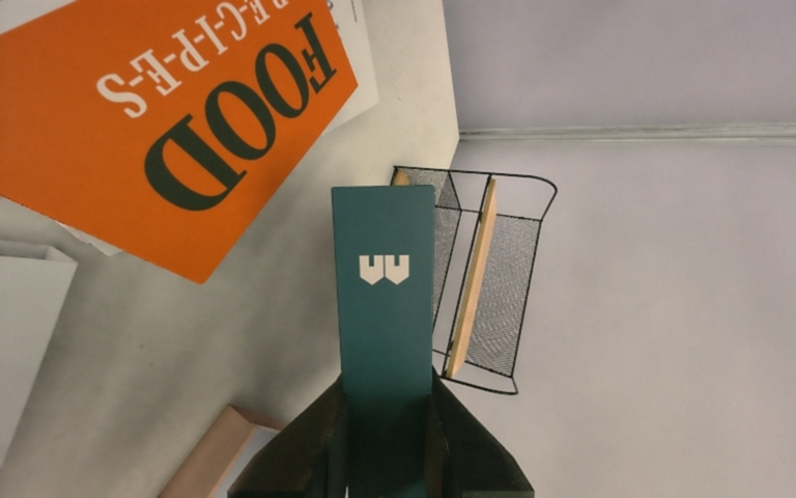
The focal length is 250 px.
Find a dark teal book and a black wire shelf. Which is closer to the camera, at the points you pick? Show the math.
Dark teal book: at (396, 298), depth ≈ 10.2 cm
Black wire shelf: at (480, 247), depth ≈ 35.2 cm
Comparison: 10.2 < 35.2
Closer to the camera: dark teal book
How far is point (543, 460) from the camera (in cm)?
43.6
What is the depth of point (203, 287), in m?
0.197
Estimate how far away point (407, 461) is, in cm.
11.7
